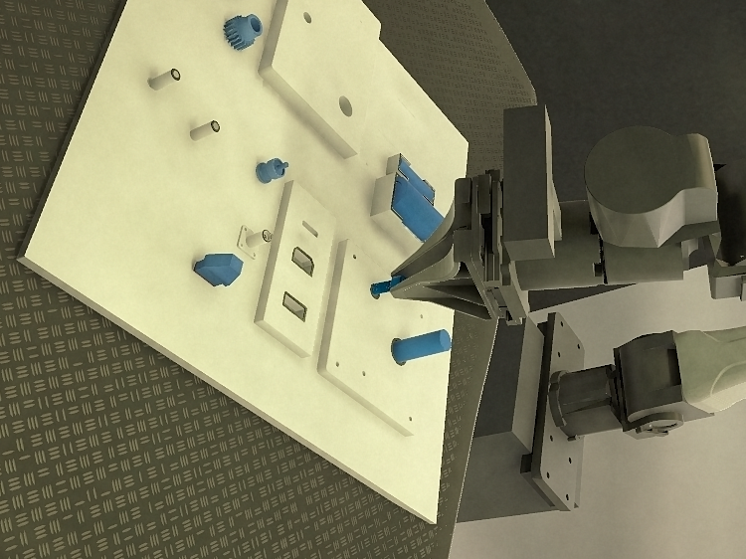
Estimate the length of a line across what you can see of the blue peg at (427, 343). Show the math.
Actual size ≈ 4.5 cm
Opposite edges: (393, 353), (450, 338)
Apparent size = √((450 - 393)² + (353 - 338)²) = 59 px
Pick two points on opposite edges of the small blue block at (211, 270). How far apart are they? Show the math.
Actual size ≈ 3.0 cm
Opposite edges: (192, 270), (241, 270)
Apparent size = 241 - 192 = 49 px
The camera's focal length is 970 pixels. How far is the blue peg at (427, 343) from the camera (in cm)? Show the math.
Distance = focal length × actual size / apparent size = 970 × 4.5 / 59 = 74.0 cm
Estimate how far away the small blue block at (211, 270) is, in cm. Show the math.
Distance = focal length × actual size / apparent size = 970 × 3.0 / 49 = 59.4 cm
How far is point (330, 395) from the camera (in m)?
0.660
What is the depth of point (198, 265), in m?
0.581
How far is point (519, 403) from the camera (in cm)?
91.0
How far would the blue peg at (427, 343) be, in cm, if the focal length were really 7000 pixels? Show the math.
Distance = focal length × actual size / apparent size = 7000 × 4.5 / 59 = 533.9 cm
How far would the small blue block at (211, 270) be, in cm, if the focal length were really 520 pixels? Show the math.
Distance = focal length × actual size / apparent size = 520 × 3.0 / 49 = 31.8 cm
